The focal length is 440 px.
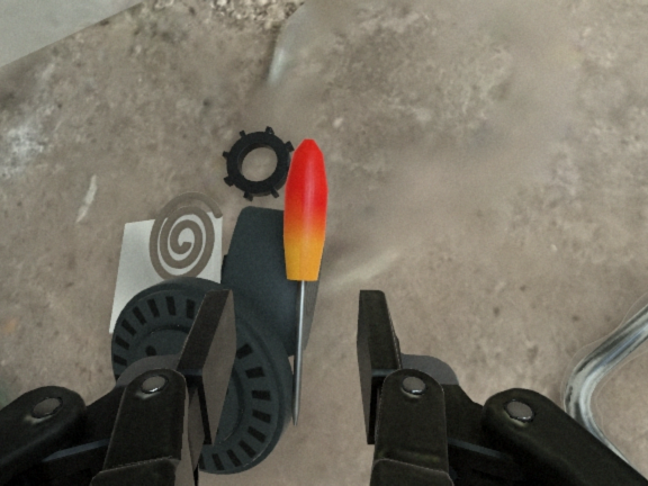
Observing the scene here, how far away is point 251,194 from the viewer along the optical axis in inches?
12.02

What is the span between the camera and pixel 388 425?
75 millimetres

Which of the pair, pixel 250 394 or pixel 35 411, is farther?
pixel 250 394

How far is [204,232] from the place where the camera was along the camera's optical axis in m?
0.277

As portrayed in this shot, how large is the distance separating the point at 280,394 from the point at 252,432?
30 millimetres

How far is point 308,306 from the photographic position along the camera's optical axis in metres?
0.263

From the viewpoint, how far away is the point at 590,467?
69 mm

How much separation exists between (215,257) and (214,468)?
0.125 m

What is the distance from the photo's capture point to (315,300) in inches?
11.21

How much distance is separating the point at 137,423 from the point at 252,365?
16.0cm

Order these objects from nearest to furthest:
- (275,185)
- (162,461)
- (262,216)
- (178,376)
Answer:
(162,461)
(178,376)
(262,216)
(275,185)

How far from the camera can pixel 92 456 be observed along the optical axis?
0.078 metres

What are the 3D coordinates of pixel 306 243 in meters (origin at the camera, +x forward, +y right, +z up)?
(0.233, -0.010, 0.000)

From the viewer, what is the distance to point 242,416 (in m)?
0.242

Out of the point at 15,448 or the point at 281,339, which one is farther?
the point at 281,339

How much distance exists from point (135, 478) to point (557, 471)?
0.063m

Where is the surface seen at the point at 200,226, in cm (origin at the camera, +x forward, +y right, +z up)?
(27.9, -7.9, 1.0)
